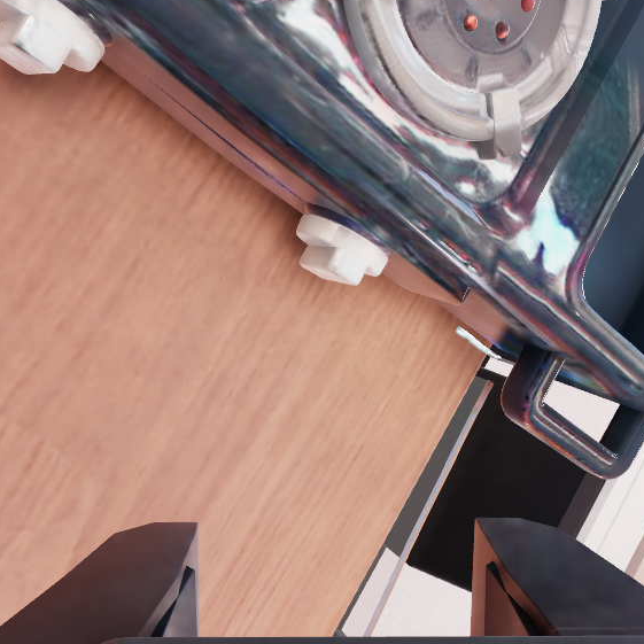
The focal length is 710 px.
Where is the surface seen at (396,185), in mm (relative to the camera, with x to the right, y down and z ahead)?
(18, -34, 173)

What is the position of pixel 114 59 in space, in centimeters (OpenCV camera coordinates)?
(-4.8, -6.1, 16.2)

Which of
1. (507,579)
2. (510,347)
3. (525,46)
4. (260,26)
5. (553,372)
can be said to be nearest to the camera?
(507,579)

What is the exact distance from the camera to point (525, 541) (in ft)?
0.294

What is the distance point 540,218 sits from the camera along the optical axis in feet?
0.657

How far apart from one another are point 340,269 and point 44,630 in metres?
0.126

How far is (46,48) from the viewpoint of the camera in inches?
5.35

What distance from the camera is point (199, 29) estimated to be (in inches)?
5.57

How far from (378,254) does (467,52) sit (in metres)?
0.055

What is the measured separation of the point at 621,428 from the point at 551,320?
7.3 centimetres

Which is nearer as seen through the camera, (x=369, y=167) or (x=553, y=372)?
(x=369, y=167)

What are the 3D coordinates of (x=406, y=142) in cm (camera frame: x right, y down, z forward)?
(2.1, -4.5, 17.6)

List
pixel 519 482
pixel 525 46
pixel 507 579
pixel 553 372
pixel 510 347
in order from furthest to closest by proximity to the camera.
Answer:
pixel 519 482
pixel 510 347
pixel 553 372
pixel 525 46
pixel 507 579

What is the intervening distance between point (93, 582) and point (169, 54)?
10.8 centimetres

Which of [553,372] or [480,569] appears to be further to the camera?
[553,372]

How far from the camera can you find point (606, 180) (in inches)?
8.31

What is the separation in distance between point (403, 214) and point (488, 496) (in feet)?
1.495

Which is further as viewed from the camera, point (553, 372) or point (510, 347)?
point (510, 347)

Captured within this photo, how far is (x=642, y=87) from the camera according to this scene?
210 mm

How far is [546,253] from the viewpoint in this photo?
0.672ft

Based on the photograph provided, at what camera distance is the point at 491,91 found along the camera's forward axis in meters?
0.180

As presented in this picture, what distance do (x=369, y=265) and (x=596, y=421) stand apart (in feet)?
4.703

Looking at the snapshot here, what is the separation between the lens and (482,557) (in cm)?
9.3
